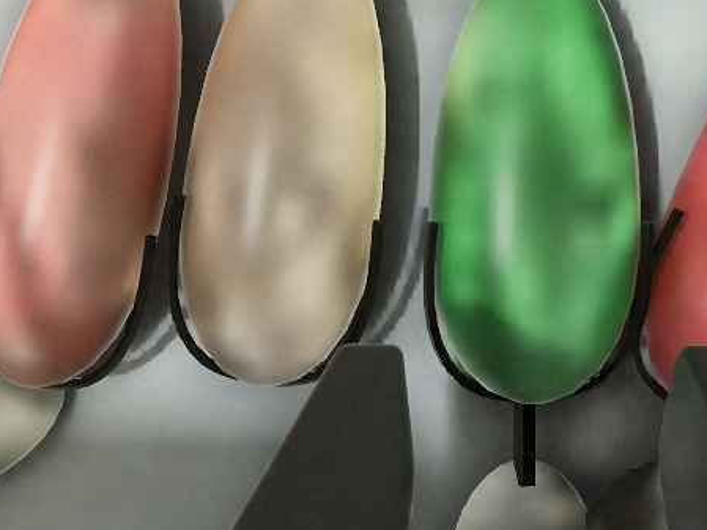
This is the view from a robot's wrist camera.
camera to the spot at pixel x=101, y=447 distance pls
Answer in centimeters. I'd estimate 11.4 centimeters.
In this picture, how far from the camera is the spot at pixel x=526, y=261? Answer in centimeters. Approximately 10.1 centimeters.
Give an estimate of the distance between the spot at pixel x=583, y=32 and the spot at pixel x=111, y=430. Answer in centimeters. Straight line: 4.9 centimeters.
Taking depth into account, what's the distance between the spot at pixel x=704, y=236 and the spot at pixel x=101, y=447? Answer in centimeters. Estimated: 5.0 centimeters.
